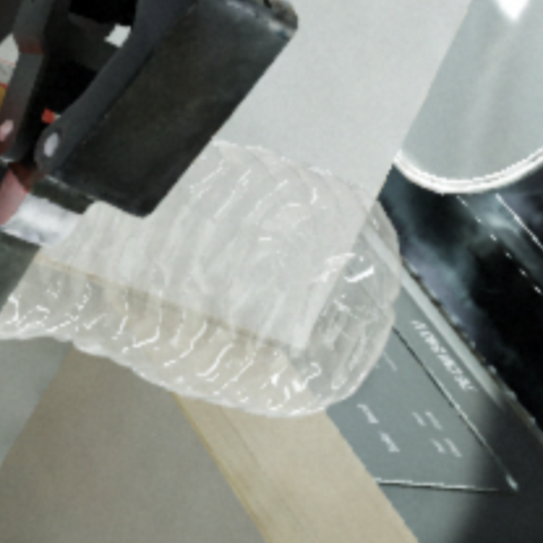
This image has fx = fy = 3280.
**How far back from the lens is point (105,45) (millimetres)?**
721 millimetres.

**Give me the depth of point (19,398). Report lengths in millimetres.**
968 millimetres.

**between point (77,27) and point (502,293) which is further from camera**
Point (502,293).

**How far into the scene is point (27,445), counting from the camera (millimetres)?**
969 millimetres.

**Give the 3D distance separating point (116,37) and point (502,293). Report lengths in millimetres.**
866 millimetres.

**Which one's further back, point (116,37) or point (257,14)?**
Point (116,37).

